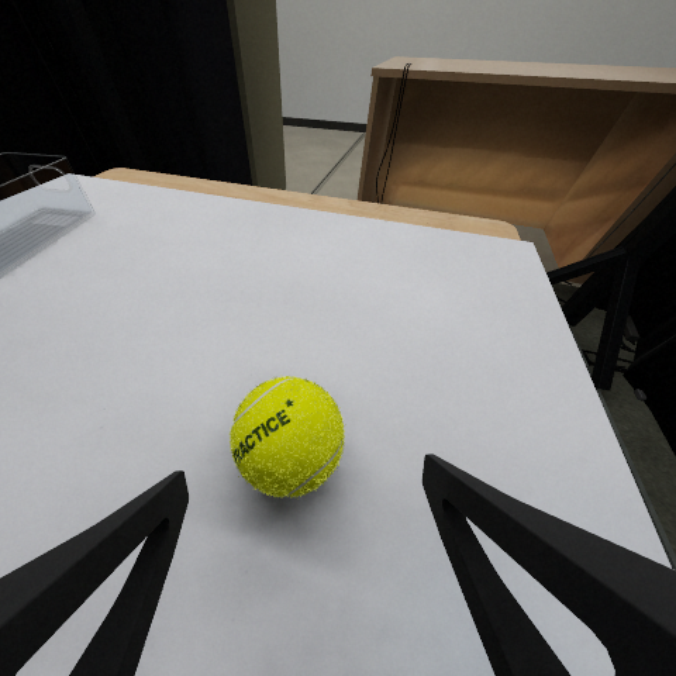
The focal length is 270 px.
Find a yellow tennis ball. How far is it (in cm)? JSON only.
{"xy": [275, 445], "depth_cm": 13.0}
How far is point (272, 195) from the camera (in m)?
0.506
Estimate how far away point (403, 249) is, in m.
0.354
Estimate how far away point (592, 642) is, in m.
0.130
